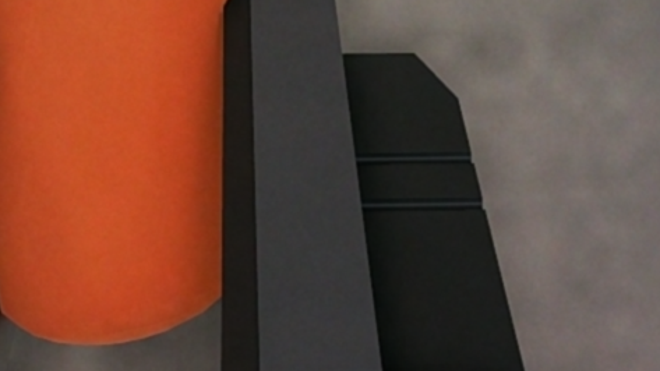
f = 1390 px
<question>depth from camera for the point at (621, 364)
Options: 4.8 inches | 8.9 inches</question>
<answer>4.8 inches</answer>
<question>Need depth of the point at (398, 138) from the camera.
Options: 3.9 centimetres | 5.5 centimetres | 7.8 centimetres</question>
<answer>7.8 centimetres</answer>
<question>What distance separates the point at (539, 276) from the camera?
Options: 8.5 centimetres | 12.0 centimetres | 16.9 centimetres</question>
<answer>12.0 centimetres</answer>
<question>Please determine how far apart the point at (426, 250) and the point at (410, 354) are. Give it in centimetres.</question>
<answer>0.8 centimetres.</answer>
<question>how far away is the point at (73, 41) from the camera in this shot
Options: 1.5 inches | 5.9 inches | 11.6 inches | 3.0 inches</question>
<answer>3.0 inches</answer>
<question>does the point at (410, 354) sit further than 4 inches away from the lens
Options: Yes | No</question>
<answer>No</answer>
